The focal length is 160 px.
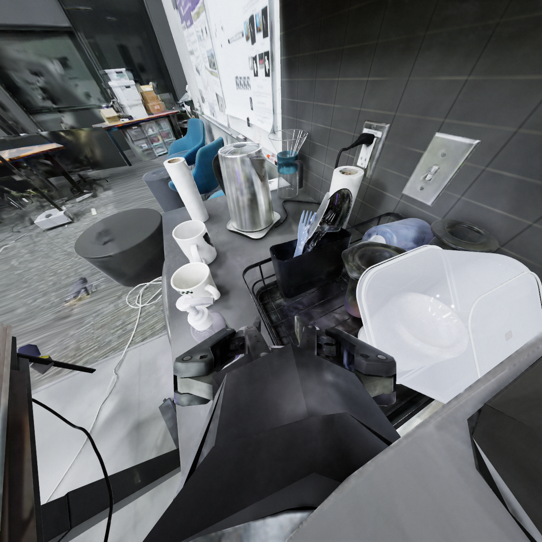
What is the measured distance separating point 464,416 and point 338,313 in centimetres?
37.9

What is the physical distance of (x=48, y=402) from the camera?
104.5 cm

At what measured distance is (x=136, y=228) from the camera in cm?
145.9

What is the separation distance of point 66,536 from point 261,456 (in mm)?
730

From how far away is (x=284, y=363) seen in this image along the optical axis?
0.200 feet

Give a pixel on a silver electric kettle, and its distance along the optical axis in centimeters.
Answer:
(247, 196), 47.0 centimeters

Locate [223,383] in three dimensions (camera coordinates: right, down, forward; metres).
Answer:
(-0.019, 0.046, 0.068)

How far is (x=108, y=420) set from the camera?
38.12 inches

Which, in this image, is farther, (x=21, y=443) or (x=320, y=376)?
(x=21, y=443)

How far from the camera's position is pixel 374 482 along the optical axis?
1.5 cm

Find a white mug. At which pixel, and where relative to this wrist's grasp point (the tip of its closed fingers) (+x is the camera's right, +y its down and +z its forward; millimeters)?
[196,275], offset (-199, -54, 218)

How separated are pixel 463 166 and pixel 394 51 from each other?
252mm

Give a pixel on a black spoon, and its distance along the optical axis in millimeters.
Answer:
[336,219], 300 millimeters

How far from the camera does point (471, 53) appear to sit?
238mm

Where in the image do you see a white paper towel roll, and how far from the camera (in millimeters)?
(192, 196), 572 millimeters

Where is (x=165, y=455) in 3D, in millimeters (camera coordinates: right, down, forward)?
(-421, 740, 659)

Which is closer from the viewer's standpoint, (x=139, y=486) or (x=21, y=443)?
(x=21, y=443)

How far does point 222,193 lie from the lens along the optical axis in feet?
5.058

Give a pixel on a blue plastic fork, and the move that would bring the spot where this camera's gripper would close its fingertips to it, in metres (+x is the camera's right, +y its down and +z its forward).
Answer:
[304, 234], offset (0.058, -0.137, 0.128)

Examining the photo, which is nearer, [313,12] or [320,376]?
[320,376]

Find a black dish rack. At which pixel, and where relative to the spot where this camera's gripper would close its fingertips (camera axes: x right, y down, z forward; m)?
(258, 303), offset (-0.033, -0.002, 0.117)

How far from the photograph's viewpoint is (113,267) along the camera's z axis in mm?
1364

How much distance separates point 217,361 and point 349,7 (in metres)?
0.688
